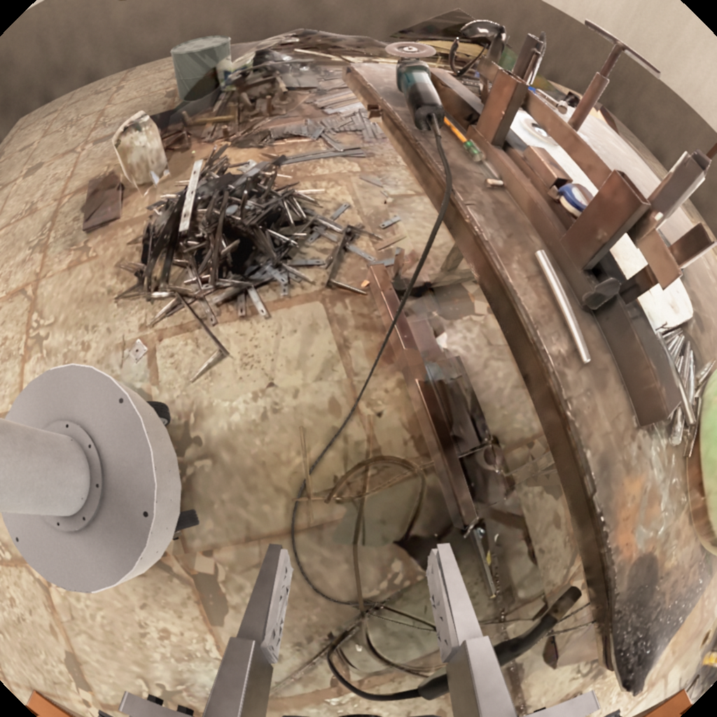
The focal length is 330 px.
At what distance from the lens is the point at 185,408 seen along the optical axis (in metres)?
0.929

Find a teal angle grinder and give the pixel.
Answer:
(409, 75)

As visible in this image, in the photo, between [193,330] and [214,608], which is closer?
[214,608]

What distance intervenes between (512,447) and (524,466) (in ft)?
0.274

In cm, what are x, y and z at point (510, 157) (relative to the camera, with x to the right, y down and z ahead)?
(23.1, -30.5, 40.3)

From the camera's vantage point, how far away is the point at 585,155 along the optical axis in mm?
282

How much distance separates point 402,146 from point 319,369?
0.716 m

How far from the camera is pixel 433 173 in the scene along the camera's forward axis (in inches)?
16.72

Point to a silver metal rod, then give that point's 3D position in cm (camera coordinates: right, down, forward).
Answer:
(543, 258), at (22.9, -12.4, 35.5)

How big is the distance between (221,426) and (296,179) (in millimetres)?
1116

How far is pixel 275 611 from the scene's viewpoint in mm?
76

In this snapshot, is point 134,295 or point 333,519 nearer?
point 333,519

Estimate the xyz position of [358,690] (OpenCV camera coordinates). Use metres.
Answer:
(-0.001, 0.616, 0.397)

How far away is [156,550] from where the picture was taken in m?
0.549

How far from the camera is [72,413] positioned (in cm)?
55.3

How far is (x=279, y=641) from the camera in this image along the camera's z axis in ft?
0.235

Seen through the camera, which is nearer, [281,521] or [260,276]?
[281,521]

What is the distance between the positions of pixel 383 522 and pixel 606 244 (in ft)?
2.919

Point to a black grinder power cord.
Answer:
(438,141)

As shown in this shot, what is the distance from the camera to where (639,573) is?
237mm
